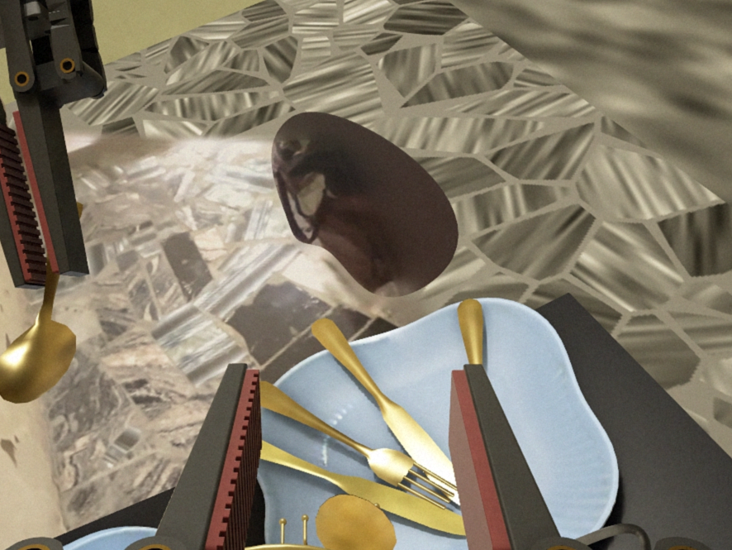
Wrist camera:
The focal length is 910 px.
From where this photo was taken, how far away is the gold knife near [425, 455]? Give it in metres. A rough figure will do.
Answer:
That's 0.67 m.
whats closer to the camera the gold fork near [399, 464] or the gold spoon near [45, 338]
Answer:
The gold spoon.
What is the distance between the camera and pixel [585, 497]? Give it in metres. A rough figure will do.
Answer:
I'd estimate 0.62 m.
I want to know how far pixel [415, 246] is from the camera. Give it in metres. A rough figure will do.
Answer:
1.87 m, roughly.
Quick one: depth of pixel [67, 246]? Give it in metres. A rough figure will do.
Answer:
It's roughly 0.37 m from the lens.
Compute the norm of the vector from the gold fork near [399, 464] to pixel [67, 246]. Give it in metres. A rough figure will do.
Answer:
Close to 0.36 m.
